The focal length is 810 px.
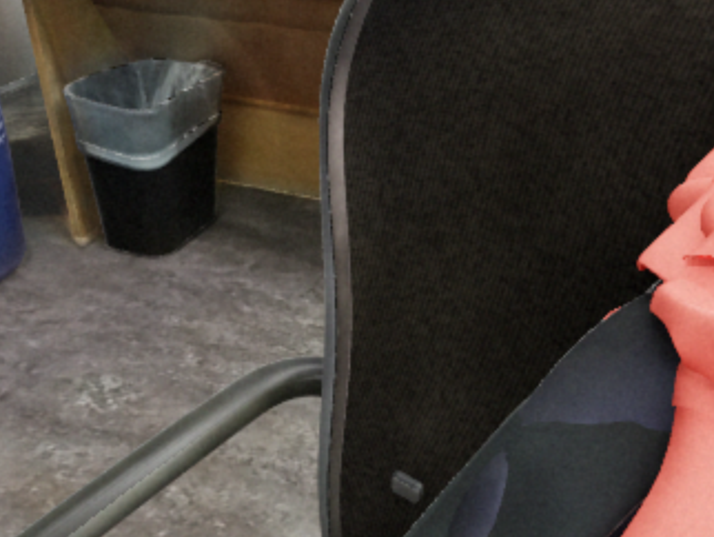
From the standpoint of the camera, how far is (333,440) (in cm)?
49.6

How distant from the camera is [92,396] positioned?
1561 millimetres

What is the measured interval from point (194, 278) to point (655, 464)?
1748mm

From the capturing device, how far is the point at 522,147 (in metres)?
0.436

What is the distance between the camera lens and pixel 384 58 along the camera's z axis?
45.9 centimetres

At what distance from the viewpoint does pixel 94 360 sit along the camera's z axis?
1.661 metres

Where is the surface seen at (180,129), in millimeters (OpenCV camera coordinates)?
(-407, -316, 1962)

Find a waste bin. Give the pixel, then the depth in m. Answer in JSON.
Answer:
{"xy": [118, 125], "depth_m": 1.846}

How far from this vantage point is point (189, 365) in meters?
1.654

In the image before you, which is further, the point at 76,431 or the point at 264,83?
the point at 264,83

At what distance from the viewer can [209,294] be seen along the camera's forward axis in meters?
1.896

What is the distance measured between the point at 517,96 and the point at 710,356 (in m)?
0.210

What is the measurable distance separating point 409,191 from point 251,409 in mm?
159

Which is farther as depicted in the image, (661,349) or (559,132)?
(559,132)

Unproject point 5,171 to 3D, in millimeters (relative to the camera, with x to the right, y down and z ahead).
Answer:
(-785, -209, 1900)

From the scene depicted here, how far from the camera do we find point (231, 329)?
69.69 inches

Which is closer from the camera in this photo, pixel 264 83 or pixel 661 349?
pixel 661 349

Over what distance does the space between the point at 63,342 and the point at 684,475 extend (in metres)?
1.625
